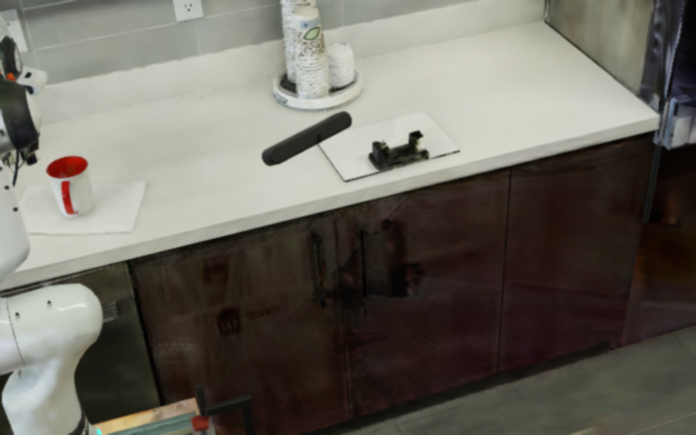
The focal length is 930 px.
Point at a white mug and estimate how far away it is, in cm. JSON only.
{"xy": [72, 174], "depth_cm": 207.8}
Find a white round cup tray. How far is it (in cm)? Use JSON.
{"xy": [351, 92], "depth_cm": 239.2}
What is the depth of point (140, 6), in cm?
232.3
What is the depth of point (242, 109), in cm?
241.3
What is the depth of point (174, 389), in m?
2.279
